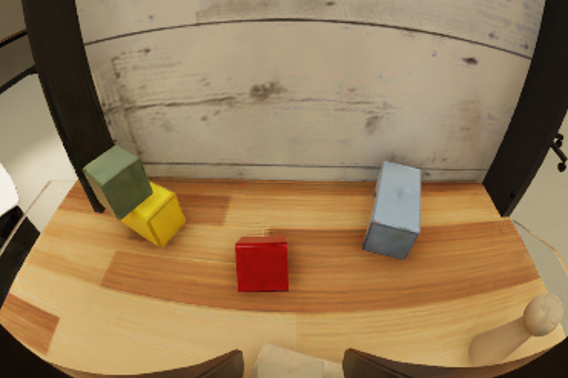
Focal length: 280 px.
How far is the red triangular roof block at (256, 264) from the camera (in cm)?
15.4
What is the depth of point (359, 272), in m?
0.15
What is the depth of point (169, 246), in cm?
16.7
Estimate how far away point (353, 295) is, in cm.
14.2
